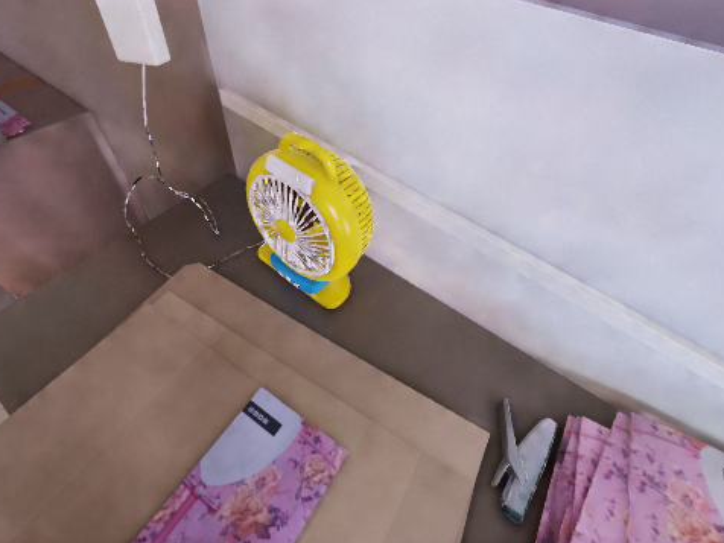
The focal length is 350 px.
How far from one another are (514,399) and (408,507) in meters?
0.251

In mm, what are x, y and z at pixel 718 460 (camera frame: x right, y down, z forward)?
(487, 260, 505)

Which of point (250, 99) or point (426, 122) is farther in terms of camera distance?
point (250, 99)

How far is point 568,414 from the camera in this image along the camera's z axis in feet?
1.918

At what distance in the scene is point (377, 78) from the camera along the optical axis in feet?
1.563

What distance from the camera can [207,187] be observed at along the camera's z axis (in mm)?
827

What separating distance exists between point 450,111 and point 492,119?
0.053 metres

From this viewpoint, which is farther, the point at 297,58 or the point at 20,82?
the point at 20,82

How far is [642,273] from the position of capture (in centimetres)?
43.9

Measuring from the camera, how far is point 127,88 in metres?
0.861

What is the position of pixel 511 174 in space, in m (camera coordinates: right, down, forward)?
(0.188, -0.124, 0.454)

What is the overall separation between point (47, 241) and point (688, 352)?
63.70 inches

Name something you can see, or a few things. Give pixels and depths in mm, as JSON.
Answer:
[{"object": "flat sheet", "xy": [415, 513], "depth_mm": 458}, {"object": "white power strip", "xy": [122, 23], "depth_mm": 463}]

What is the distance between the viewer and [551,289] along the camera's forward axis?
51.2 centimetres

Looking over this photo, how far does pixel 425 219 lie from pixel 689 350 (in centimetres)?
37.1

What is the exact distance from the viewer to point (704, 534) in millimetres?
443

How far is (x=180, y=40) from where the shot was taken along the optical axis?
664mm

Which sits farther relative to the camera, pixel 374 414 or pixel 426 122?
pixel 374 414
